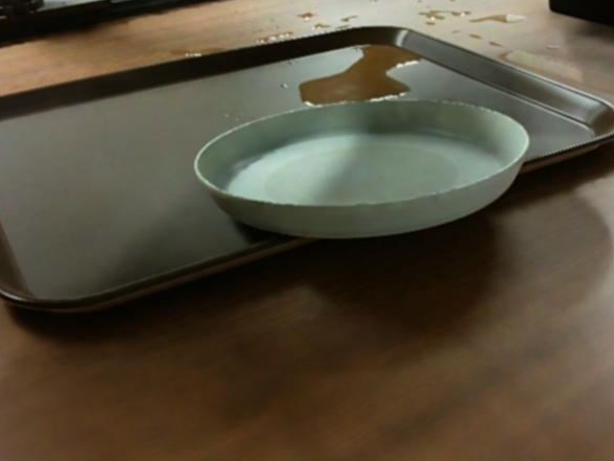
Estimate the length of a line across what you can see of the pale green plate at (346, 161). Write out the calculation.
Real size ≈ 18.1 cm
Edge pixels: (199, 181), (526, 156)
Size in pixels = √((526 − 199)² + (181 − 156)²) = 328 px
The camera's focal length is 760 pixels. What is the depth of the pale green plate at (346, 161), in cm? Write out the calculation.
Depth = focal length × real size / size in pixels = 760 × 18.1 / 328 = 41.9 cm
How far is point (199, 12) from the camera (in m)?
0.840
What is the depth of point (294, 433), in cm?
28.4
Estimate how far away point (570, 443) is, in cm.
27.4
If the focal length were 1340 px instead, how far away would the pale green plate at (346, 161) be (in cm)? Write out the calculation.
Depth = focal length × real size / size in pixels = 1340 × 18.1 / 328 = 73.9 cm
